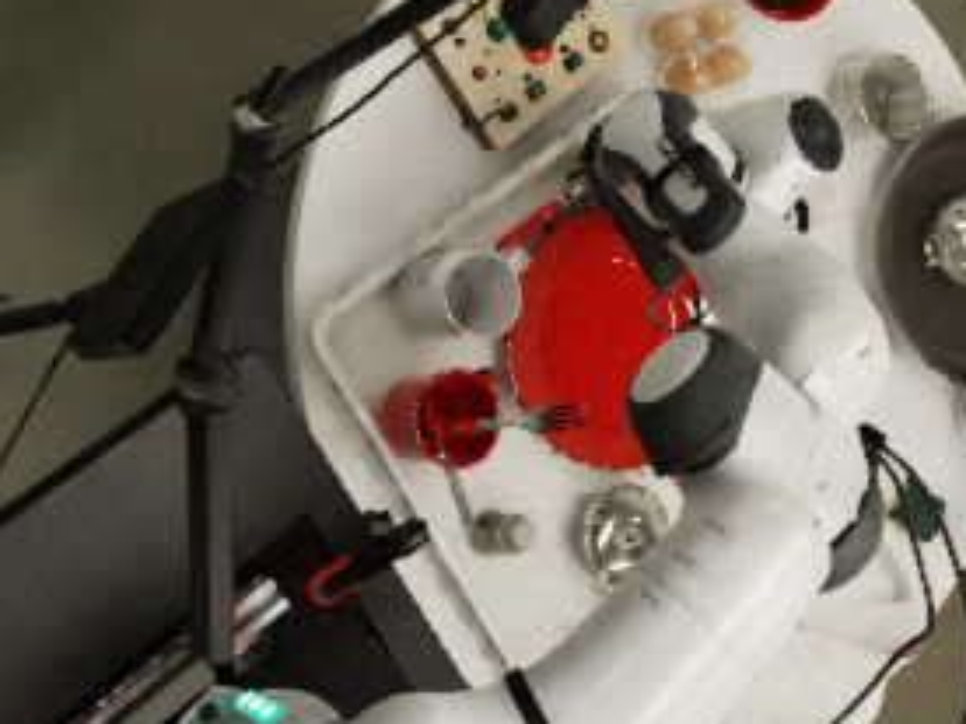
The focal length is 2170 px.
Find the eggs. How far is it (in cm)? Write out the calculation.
Position in the image: (712, 47)
Endpoints: (655, 63), (744, 34)
Apparent size = sqrt((744 - 655)^2 + (63 - 34)^2) = 94 px
Real size ≈ 9.8 cm
Depth = focal length * real size / apparent size = 2170 * 9.8 / 94 = 226.2 cm
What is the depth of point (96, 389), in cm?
260.5
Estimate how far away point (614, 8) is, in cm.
221.2
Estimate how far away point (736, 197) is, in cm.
168.4
